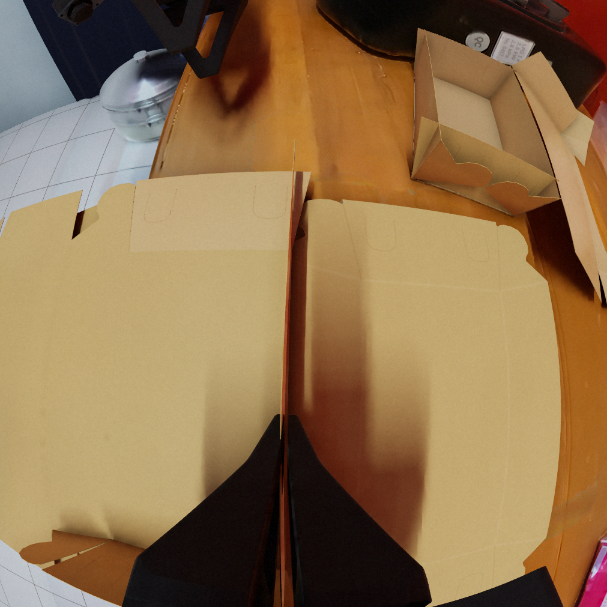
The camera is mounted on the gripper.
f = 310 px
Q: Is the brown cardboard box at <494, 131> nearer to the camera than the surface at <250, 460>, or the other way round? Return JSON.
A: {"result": "surface at <250, 460>"}
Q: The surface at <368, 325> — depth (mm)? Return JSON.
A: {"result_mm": 156}
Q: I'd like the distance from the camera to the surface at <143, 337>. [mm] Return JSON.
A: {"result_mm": 140}
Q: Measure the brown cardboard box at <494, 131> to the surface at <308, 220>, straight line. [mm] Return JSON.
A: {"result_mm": 224}
